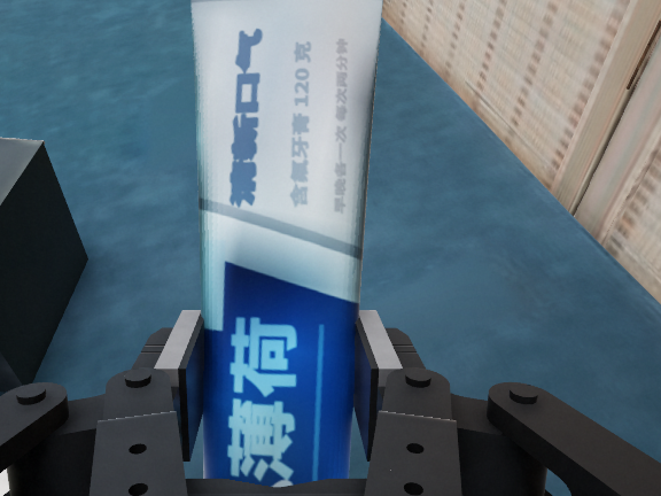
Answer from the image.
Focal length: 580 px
How far away from the viewer does pixel x=309, y=387 sit? (Unit: centimetres) Tell me briefly.
Depth: 13.5 cm.

Of pixel x=621, y=170 and pixel x=385, y=477, which is a longer way from the camera? Answer in a sentence.
Pixel x=621, y=170 is further.

Let me know the depth of pixel x=643, y=28. (Unit: centimetres) Tell me briefly.
Roughly 37.0 cm.

Is pixel x=274, y=170 more than 20 cm from where the picture was taken?
No.

Using depth, how far is pixel x=309, y=387 from pixel x=185, y=404? (Unit: centimetres) Answer in a sentence.
That's roughly 3.0 cm.

